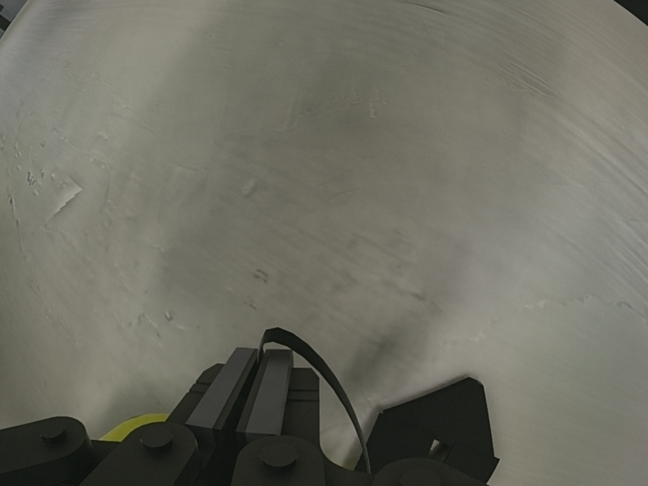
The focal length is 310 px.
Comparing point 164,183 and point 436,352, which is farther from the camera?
point 164,183

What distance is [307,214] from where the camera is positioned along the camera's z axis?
12.5 cm

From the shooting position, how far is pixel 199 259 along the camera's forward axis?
131mm

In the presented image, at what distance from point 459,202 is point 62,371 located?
9.66 inches

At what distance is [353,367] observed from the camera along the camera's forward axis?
0.114 metres

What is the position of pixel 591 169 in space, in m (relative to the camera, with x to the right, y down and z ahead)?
(0.127, -0.035, 0.106)

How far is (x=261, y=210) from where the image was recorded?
0.422 feet

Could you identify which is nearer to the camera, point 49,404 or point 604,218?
point 604,218

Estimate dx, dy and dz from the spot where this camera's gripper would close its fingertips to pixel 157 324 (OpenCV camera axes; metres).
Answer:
(-0.064, 0.000, 0.057)

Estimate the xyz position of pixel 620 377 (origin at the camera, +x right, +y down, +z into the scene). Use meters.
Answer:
(0.143, 0.065, 0.091)

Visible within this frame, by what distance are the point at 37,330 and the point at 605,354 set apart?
1.098 ft

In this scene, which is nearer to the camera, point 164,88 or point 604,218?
point 604,218

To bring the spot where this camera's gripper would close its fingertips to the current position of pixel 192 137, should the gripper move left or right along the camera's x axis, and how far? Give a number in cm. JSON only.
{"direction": "left", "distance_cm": 5.0}

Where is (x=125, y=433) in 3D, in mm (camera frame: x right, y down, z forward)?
(-88, 85, 100)

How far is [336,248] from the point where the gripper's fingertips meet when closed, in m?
0.064

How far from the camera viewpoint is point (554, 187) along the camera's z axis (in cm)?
10.9

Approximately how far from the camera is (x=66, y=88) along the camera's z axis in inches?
6.86

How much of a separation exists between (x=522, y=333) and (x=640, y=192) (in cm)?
10.4

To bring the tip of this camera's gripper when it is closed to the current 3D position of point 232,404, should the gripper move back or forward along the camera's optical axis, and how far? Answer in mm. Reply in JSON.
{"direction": "back", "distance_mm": 23}

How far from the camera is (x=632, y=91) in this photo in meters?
0.104

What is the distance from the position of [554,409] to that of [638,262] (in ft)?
0.272

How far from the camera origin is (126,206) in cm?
14.2

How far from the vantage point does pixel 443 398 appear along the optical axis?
3.96 inches

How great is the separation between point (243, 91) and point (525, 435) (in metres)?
0.208

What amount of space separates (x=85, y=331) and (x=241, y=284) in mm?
109
